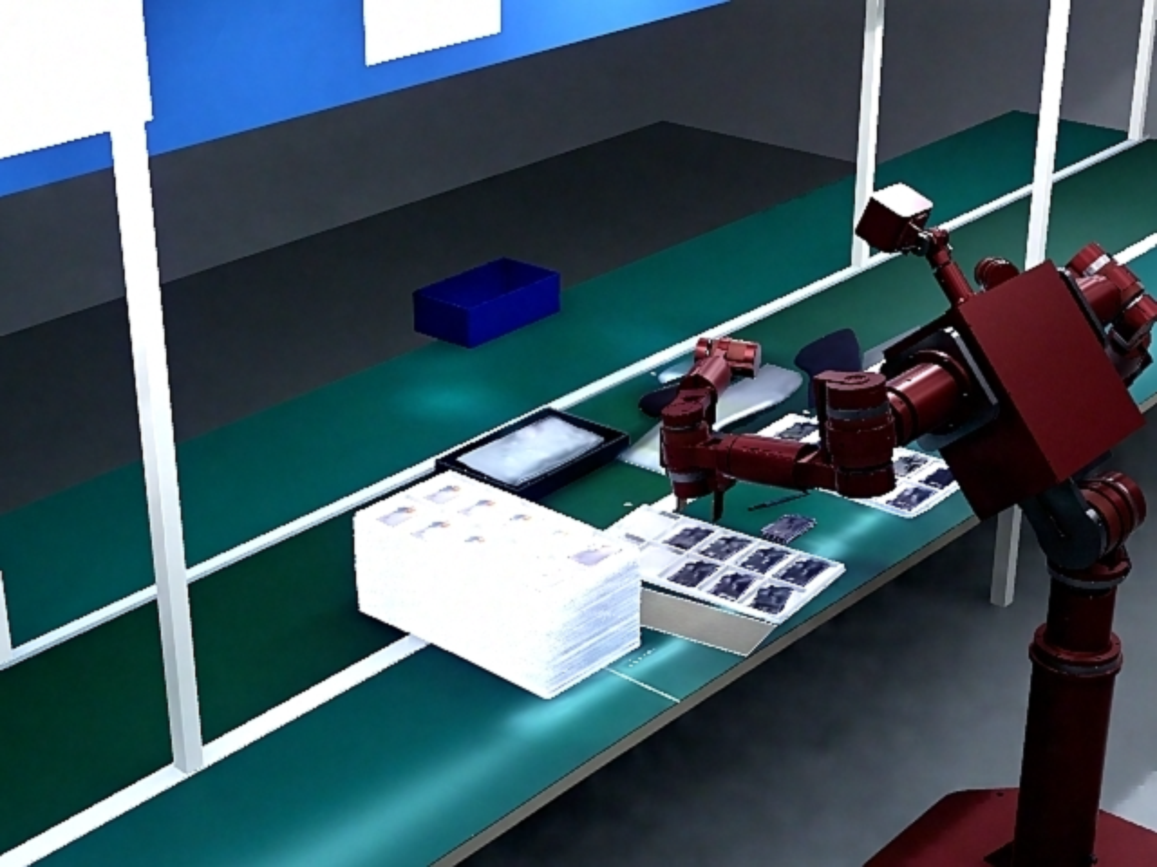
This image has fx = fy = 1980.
Estimate the true distance between the gray sheet at (747, 638) and the white rail at (342, 685). -> 0.63 meters
What's the overall length of the blue bin at (507, 289)? -> 0.35 meters
The blue bin at (507, 289) is how far from the white tray at (671, 559)? -> 1.33 meters
